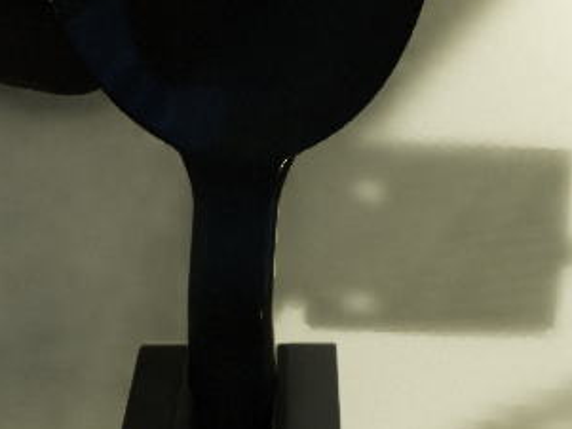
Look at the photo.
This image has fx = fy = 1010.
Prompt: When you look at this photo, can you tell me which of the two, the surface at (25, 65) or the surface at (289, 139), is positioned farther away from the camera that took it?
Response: surface at (25, 65)

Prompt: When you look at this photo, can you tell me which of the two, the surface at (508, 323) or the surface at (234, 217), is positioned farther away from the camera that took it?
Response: surface at (508, 323)

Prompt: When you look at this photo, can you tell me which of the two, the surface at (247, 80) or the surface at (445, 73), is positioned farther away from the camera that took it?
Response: surface at (445, 73)

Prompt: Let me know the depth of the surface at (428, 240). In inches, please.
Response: 5.7

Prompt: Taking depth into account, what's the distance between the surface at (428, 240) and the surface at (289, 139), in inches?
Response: 2.0

